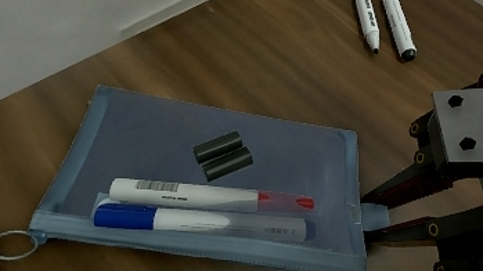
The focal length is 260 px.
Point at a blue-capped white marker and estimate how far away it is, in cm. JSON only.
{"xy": [159, 220], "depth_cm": 17.4}
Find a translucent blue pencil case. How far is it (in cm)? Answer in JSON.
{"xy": [130, 123], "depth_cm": 21.3}
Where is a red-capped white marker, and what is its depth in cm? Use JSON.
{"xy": [140, 194], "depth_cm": 18.1}
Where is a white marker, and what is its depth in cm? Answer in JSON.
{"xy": [407, 51], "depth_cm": 29.8}
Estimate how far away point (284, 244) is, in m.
0.174
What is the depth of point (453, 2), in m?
0.383
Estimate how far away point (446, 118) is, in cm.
8.7
